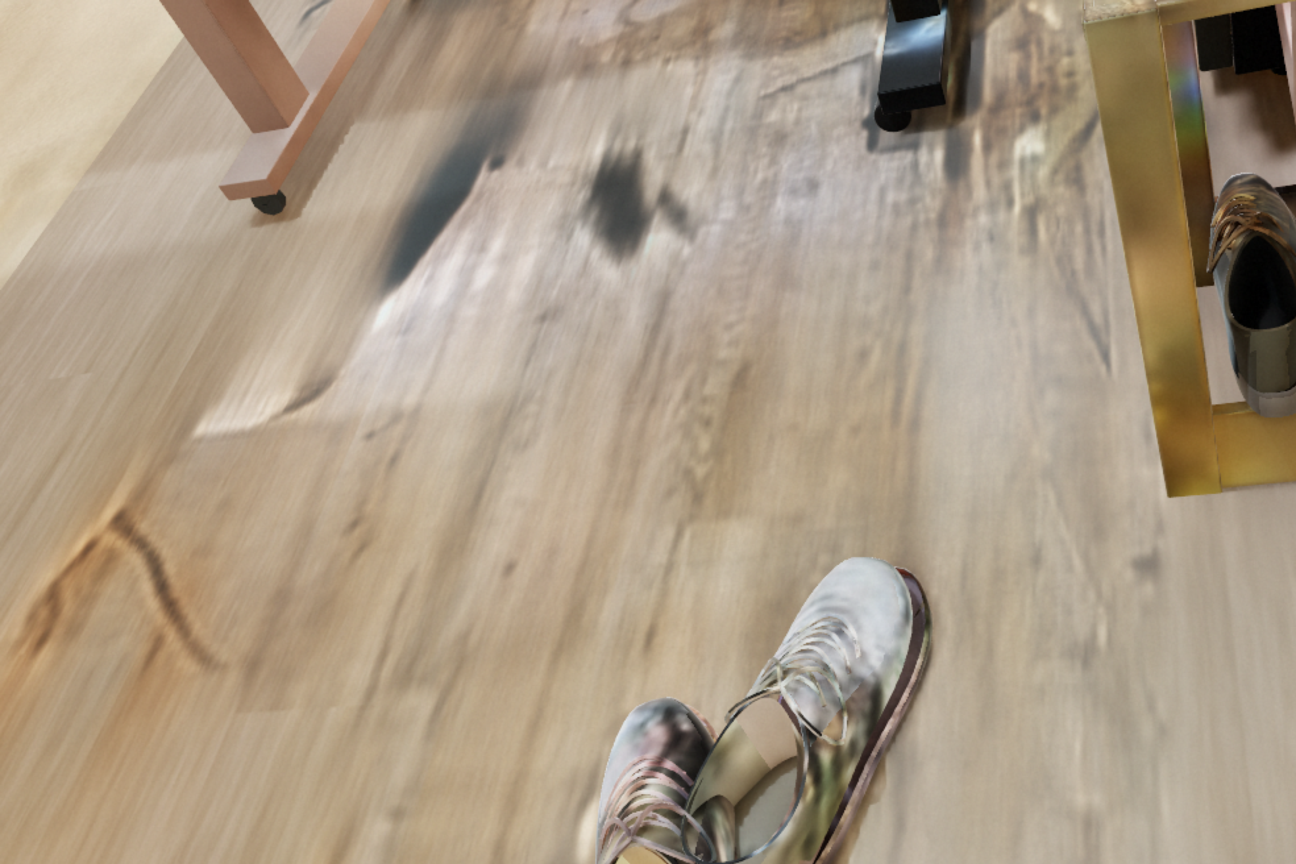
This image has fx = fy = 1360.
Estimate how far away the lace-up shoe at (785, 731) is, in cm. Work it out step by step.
True size ≈ 11.9 cm
Endpoints: (733, 707), (873, 773)
Size in the image = √((873 - 733)² + (773 - 707)²) = 155 px
Depth = focal length · true size / size in the image = 1360 · 11.9 / 155 = 104.4 cm
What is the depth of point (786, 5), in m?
1.859
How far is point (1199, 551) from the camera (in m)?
1.104
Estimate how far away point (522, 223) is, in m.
1.691
